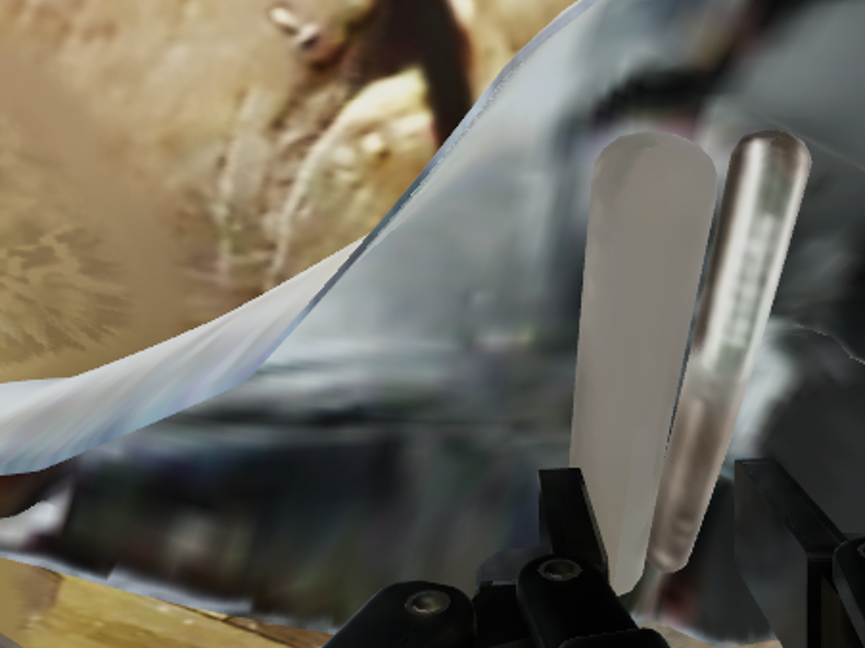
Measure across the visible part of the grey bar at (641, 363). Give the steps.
Physical size ≈ 1.9 cm
Endpoints: (577, 351), (680, 371)
Size in pixels = sqrt((680 - 577)^2 + (371 - 351)^2) = 105 px
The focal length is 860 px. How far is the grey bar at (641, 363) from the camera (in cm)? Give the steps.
Distance = focal length * physical size / size in pixels = 860 * 1.9 / 105 = 15.6 cm
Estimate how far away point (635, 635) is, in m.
0.096
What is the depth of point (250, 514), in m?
0.199
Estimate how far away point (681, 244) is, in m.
0.132
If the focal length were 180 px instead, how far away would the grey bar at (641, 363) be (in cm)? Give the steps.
Distance = focal length * physical size / size in pixels = 180 * 1.9 / 105 = 3.3 cm
